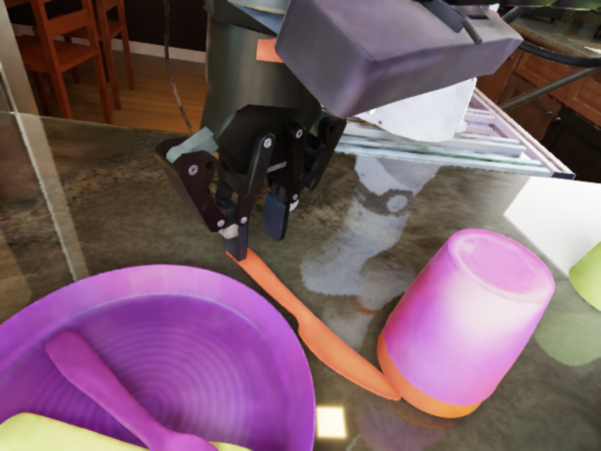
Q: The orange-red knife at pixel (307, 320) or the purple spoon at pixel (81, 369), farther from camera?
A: the orange-red knife
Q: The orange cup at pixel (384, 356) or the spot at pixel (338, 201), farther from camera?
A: the spot at pixel (338, 201)
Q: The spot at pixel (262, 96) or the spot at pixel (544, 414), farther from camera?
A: the spot at pixel (544, 414)
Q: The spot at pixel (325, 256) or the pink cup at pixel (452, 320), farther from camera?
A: the spot at pixel (325, 256)
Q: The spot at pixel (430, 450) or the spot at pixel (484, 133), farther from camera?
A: the spot at pixel (484, 133)
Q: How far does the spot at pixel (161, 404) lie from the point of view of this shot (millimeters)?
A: 204 mm
